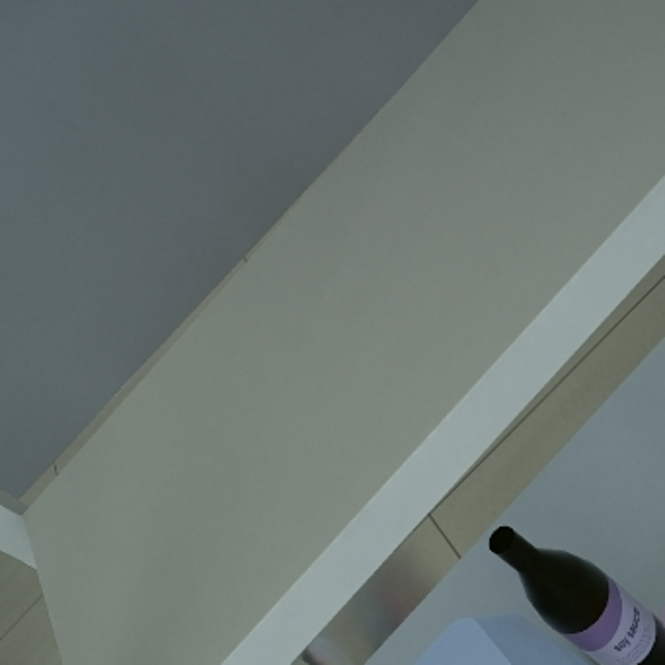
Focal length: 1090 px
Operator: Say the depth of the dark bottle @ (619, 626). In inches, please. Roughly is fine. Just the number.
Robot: 41
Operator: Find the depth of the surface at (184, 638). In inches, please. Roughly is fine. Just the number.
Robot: 32
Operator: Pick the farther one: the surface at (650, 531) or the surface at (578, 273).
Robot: surface at (650, 531)
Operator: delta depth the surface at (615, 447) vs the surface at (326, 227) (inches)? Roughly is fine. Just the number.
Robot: 11
